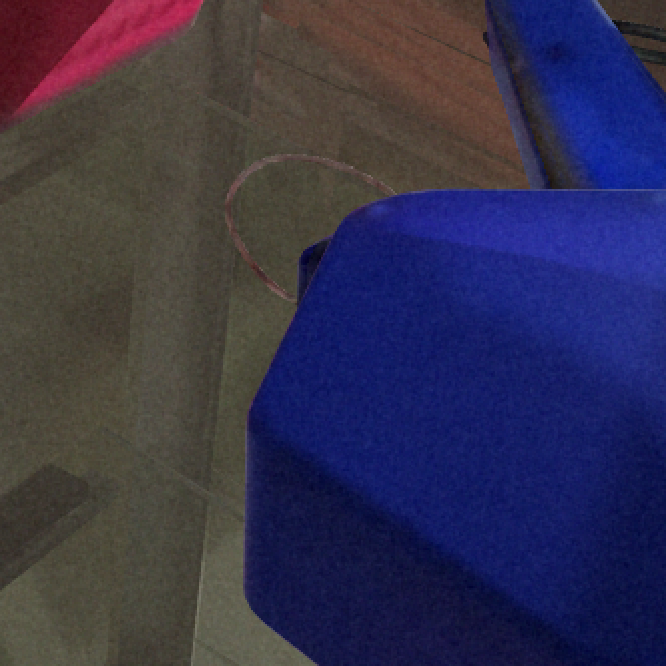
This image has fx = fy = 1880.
How far does the camera sit from the blue price label gun seen at (646, 452)? Report lengths in cm. No need to be exact. Format: JSON
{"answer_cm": 27}
From the camera, how far is the spot at (506, 237)? Report lengths in cm. No need to be exact. Format: JSON
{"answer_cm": 31}
Guess how far the spot at (440, 297) is from the lens. Report lengths in cm. No need to be exact. Format: JSON
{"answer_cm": 30}
What's the distance to the spot at (572, 137) from the camera position? Report lengths in cm. No need to be exact. Format: JSON
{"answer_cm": 35}
